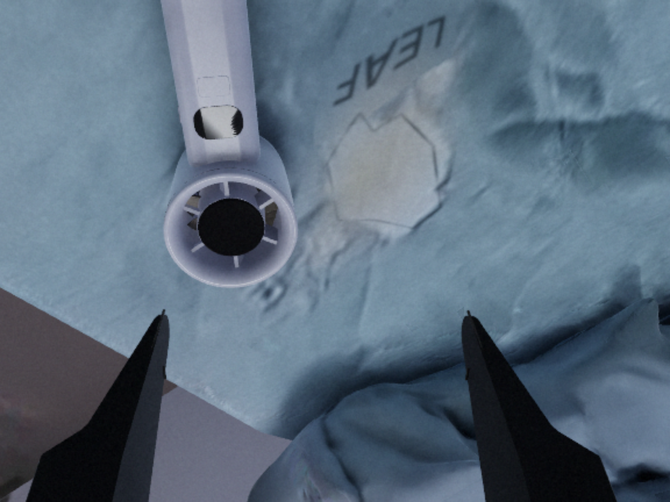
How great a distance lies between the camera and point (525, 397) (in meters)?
0.098

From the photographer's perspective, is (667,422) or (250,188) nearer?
(250,188)

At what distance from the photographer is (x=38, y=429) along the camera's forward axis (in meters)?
1.686

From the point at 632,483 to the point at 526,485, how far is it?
37.4 centimetres

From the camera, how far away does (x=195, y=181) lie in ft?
0.708

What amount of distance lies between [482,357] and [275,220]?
0.545 feet

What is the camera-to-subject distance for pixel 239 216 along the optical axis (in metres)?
0.232

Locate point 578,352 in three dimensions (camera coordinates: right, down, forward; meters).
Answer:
(0.169, 0.071, 0.406)

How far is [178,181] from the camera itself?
22.9cm

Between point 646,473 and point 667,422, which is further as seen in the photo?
point 646,473

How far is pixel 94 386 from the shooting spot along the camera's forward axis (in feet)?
5.207

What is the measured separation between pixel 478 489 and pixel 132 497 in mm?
257

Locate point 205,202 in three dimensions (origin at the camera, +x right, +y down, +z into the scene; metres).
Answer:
(-0.054, -0.020, 0.232)

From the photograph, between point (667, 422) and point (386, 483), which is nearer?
point (386, 483)

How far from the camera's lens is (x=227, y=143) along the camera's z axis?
0.728 ft

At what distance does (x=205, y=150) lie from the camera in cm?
22.2

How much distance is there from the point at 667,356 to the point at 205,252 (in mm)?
300
